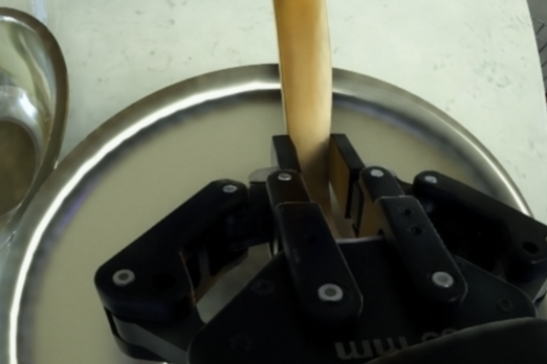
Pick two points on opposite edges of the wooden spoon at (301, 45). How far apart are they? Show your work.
Real span ≈ 2.4 cm
Endpoints: (277, 48), (330, 42)
Span in the image = √((330 - 277)² + (48 - 42)²) = 53 px
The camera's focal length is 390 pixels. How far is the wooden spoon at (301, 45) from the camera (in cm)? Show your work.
Distance from the camera = focal length × real span / span in the image = 390 × 2.4 / 53 = 17.7 cm
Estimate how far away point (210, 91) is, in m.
0.187
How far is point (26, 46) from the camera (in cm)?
24.0
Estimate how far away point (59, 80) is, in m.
0.206
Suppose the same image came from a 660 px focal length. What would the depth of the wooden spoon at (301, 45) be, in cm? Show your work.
Distance from the camera = focal length × real span / span in the image = 660 × 2.4 / 53 = 29.9 cm
